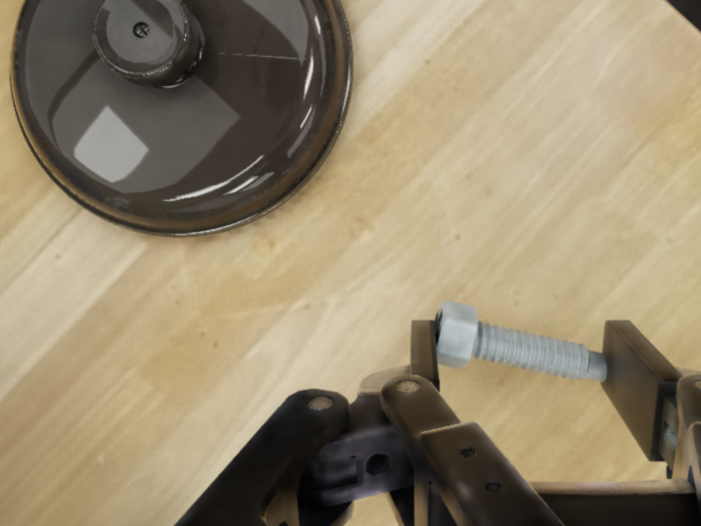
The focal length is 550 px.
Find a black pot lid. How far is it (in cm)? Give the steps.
Pixel: (149, 83)
Edges: (11, 86), (353, 86)
Size in the image = 353 − 11 = 342 px
Physical size ≈ 11.6 cm
Depth = focal length × physical size / size in the image = 550 × 11.6 / 342 = 18.7 cm
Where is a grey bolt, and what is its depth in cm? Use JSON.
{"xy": [463, 342], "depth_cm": 15.2}
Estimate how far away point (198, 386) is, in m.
0.20
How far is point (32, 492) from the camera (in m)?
0.20
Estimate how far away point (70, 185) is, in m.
0.19
